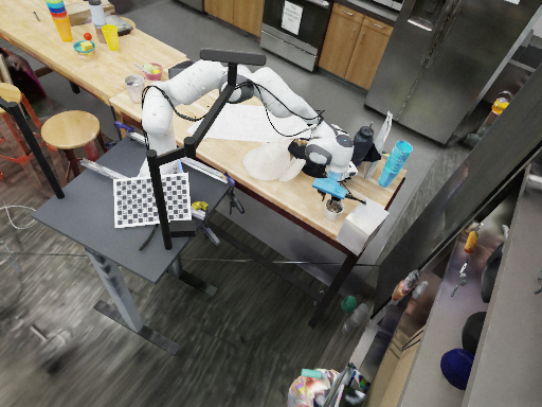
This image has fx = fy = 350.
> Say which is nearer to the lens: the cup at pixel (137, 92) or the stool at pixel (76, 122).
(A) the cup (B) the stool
A
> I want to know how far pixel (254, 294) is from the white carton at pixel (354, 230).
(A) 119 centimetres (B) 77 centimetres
A
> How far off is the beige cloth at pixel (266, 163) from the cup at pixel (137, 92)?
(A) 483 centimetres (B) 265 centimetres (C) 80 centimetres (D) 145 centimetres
C
